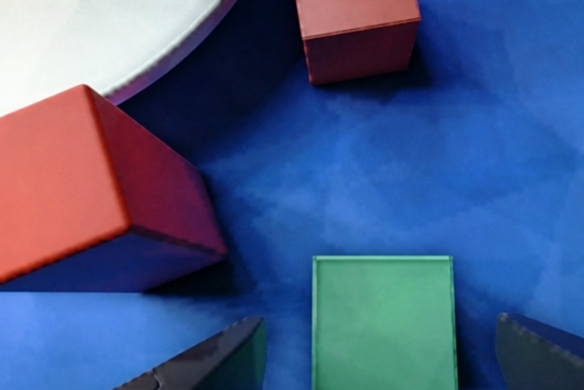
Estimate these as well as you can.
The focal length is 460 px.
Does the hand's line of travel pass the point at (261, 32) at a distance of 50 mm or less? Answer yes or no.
No.
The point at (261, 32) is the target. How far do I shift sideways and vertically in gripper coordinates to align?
3.5 cm left, 7.5 cm up.
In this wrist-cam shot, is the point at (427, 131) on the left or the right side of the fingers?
Right.
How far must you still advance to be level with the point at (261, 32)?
5.8 cm.
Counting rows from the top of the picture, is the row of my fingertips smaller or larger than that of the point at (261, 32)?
Larger.
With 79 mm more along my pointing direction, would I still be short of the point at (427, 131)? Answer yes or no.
No.
